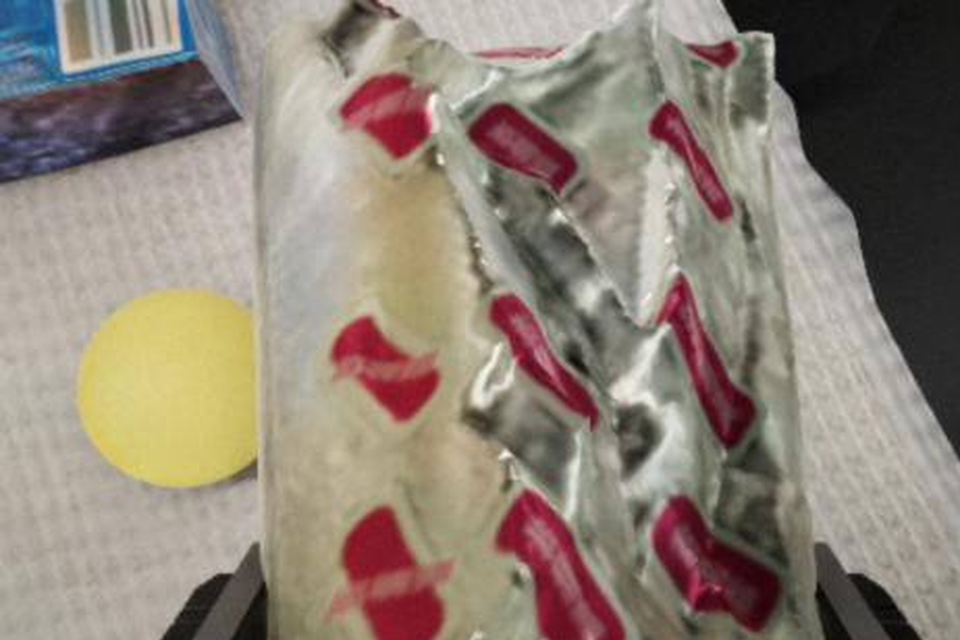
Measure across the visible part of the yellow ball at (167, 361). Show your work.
True size ≈ 5.9 cm
Edge pixels: (167, 289), (167, 485)
Apparent size = 485 − 289 = 196 px
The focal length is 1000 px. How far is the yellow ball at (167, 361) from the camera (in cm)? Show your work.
Distance = focal length × true size / apparent size = 1000 × 5.9 / 196 = 30.1 cm
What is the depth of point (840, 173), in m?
0.966
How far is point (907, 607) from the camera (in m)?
0.323
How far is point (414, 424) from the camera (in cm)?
13.3
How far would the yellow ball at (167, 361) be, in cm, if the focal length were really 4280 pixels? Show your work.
Distance = focal length × true size / apparent size = 4280 × 5.9 / 196 = 128.8 cm
